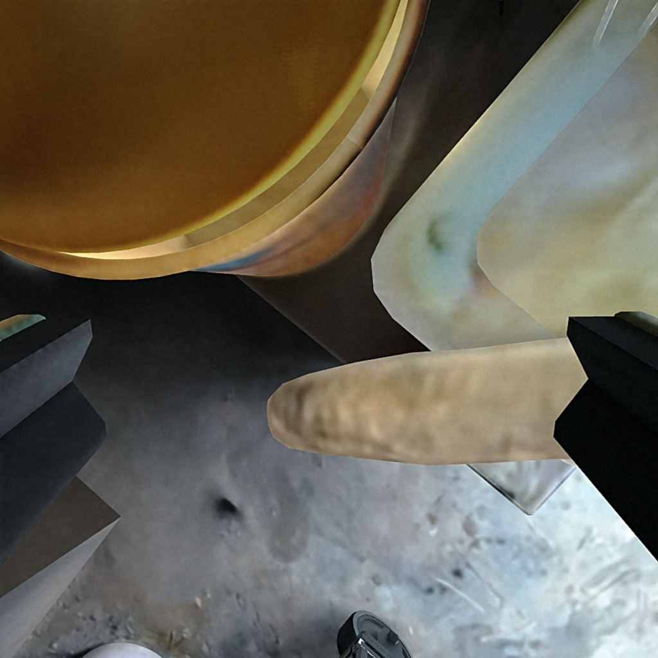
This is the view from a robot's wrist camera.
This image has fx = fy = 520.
Q1. From fingertips to the wooden stick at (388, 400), what's the distance in centimeters?
A1. 12.9 centimetres

Q2. Which direction and how far sideways to align the fingertips with the point at (465, 417) in centimeters?
A2. right: 5.5 centimetres

Q3. to point at the point at (542, 182) how must the gripper move in left right and up down
Report lengths in centimeters.
A3. right: 9.3 centimetres; up: 2.9 centimetres

Q4. Looking at this frame, how far are the fingertips from the point at (627, 279) in centimeters?
A4. 18.2 centimetres

Q5. Quick one: in the hand's frame, is the point at (465, 417) up or down from the tool line, and how far in centimeters?
A5. down: 6.3 centimetres

